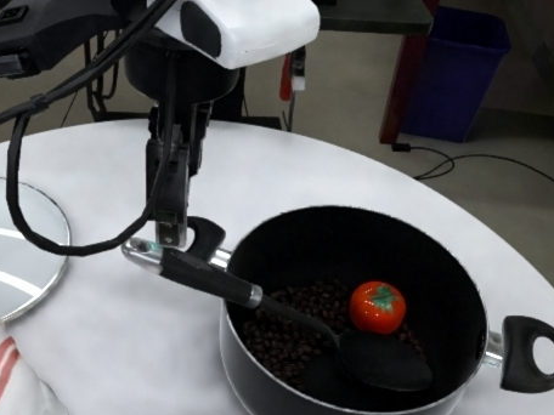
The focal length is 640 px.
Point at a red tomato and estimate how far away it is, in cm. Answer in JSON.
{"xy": [388, 312], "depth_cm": 65.4}
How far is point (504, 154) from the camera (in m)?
2.267
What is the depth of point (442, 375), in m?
0.641
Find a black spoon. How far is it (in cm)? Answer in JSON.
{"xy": [396, 358], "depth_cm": 65.6}
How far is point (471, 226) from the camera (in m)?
0.835
